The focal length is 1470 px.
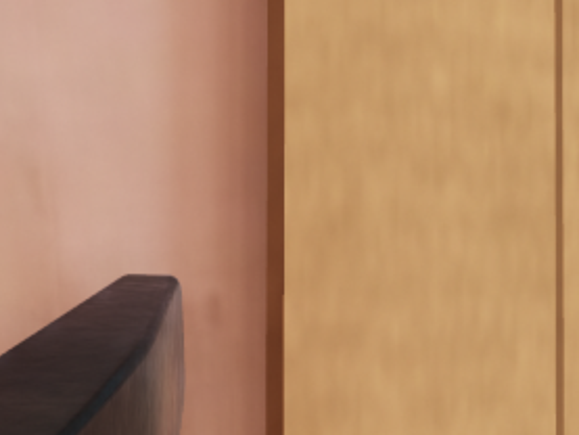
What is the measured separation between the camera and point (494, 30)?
0.416 ft

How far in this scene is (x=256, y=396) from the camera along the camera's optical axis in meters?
0.143

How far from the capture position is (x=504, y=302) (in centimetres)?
12.7

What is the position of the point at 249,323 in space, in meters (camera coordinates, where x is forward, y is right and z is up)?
(0.143, -0.004, -0.010)

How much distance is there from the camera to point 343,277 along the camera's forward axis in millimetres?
117

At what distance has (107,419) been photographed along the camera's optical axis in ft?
0.275

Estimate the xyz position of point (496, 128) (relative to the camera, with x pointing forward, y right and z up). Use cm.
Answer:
(12.7, 1.8, 0.8)

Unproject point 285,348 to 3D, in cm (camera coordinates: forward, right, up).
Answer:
(11.4, 0.0, -1.0)

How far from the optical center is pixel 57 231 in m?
0.139

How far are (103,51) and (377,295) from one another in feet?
0.129

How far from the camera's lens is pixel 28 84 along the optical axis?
139mm

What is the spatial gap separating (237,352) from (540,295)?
0.102 ft

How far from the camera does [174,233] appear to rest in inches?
5.58

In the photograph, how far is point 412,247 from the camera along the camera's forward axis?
0.121 meters

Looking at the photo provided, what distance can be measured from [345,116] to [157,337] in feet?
0.101
